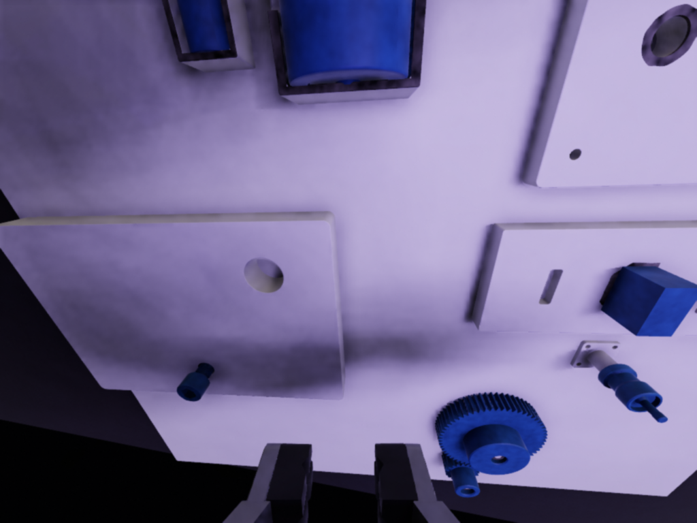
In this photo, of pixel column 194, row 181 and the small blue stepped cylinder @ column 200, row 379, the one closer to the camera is pixel column 194, row 181.
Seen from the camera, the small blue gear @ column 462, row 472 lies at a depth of 16.1 cm.
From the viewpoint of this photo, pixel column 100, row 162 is 10.2 cm away.
